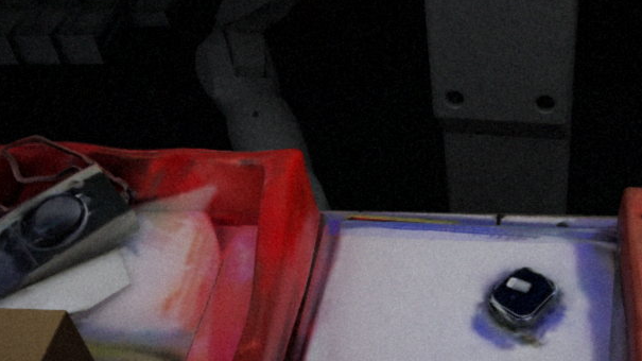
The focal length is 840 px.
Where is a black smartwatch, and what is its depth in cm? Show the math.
Position in the image: (505, 298)
Edge pixels: (505, 278), (542, 315)
Size in pixels = √((542 - 505)² + (315 - 278)²) = 52 px
Real size ≈ 4.1 cm
Distance = focal length × real size / size in pixels = 840 × 4.1 / 52 = 66.2 cm
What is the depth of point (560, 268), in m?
0.654
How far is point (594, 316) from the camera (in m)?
0.617
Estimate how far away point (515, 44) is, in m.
1.049
